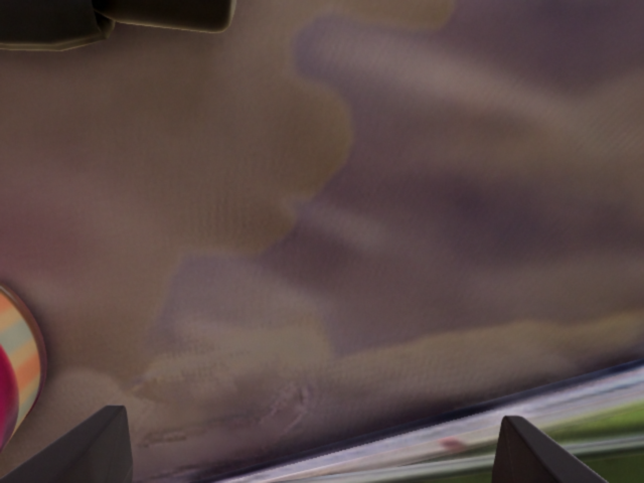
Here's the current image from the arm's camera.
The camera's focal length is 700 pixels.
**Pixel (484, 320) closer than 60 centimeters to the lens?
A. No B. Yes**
B. Yes

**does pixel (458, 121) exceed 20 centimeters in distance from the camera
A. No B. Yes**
B. Yes

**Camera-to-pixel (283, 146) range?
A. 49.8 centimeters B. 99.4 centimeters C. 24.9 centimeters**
C. 24.9 centimeters

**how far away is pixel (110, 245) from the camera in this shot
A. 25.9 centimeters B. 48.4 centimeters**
A. 25.9 centimeters

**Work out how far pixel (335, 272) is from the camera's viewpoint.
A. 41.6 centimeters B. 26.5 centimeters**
B. 26.5 centimeters

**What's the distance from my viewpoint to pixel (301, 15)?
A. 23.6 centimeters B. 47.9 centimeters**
A. 23.6 centimeters

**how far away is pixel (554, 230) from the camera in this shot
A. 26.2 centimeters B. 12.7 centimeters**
A. 26.2 centimeters

